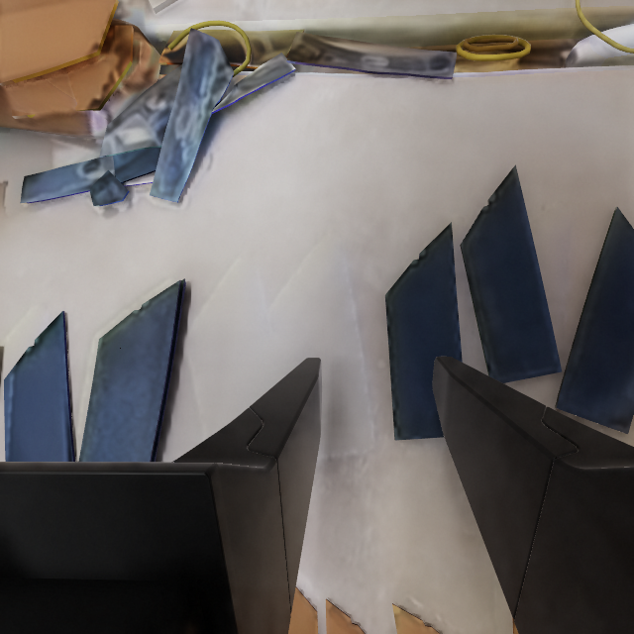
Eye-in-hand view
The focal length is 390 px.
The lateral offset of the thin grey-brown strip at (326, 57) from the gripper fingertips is 16 mm to the left.
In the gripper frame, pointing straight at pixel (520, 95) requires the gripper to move up.
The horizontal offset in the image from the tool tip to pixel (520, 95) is 49 mm to the right.
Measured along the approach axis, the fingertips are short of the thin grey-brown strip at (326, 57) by 60 mm.
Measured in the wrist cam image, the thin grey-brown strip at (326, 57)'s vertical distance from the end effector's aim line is 88 mm up.
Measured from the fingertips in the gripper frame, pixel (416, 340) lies 14 mm to the right, 2 mm up and 18 mm forward.
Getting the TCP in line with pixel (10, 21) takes 111 mm to the left and 95 mm up.
